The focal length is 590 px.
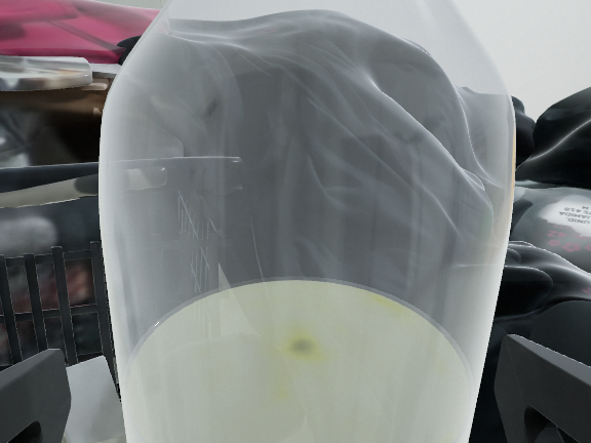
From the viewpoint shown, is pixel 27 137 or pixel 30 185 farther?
pixel 27 137

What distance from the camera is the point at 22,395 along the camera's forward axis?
0.100 meters

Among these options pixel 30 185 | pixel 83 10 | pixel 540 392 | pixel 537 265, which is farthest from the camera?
pixel 83 10

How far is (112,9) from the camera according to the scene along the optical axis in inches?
16.20

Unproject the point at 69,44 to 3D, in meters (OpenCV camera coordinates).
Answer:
(-0.128, -0.100, 0.332)

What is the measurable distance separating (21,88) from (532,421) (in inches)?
10.31

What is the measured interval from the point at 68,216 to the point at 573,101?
18.01 inches

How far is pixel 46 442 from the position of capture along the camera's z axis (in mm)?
110

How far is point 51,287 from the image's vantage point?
325 mm

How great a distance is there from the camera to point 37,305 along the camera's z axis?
302 millimetres

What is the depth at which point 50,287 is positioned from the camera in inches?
12.80

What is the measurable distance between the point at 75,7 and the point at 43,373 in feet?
1.124

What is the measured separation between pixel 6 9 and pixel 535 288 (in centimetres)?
33.4

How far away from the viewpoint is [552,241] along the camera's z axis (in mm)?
384

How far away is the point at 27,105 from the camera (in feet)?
1.032

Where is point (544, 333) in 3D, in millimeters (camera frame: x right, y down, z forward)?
(102, 46, 246)

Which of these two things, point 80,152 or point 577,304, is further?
point 80,152
